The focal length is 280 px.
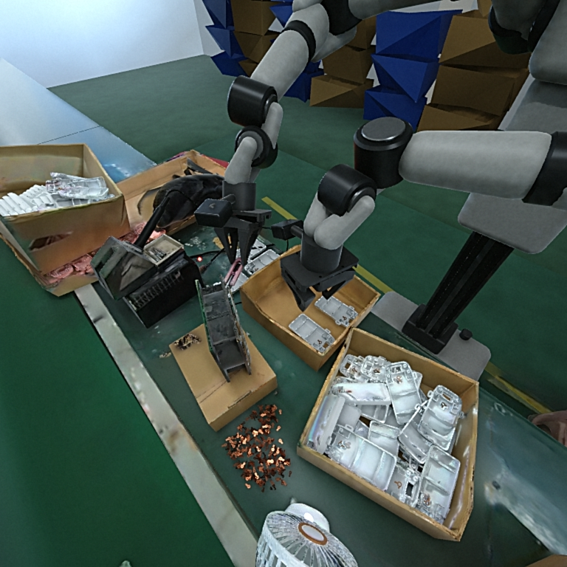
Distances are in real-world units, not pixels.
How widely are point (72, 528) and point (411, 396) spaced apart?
508 mm

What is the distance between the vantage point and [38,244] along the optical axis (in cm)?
56.2

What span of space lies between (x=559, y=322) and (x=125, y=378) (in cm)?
189.6

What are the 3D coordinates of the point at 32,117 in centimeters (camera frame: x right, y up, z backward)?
(-123.3, 81.3, -135.8)

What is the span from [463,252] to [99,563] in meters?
0.954

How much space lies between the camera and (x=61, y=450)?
42.5cm

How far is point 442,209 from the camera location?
2.028m

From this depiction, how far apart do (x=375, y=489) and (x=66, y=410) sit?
1.612 ft

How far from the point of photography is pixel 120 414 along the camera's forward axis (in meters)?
0.457

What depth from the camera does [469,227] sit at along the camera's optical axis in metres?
0.613

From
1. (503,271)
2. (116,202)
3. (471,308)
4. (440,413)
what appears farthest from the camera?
(503,271)

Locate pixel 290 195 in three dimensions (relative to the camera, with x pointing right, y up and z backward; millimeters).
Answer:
(56, 698, -2192)

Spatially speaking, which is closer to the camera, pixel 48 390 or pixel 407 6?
pixel 407 6

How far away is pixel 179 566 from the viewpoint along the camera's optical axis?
341mm

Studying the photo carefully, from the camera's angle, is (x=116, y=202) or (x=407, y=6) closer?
(x=407, y=6)

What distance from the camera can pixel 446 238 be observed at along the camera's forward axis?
181.8cm

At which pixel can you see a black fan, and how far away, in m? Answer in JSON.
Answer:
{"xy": [212, 306], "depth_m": 0.380}

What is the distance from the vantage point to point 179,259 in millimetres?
568
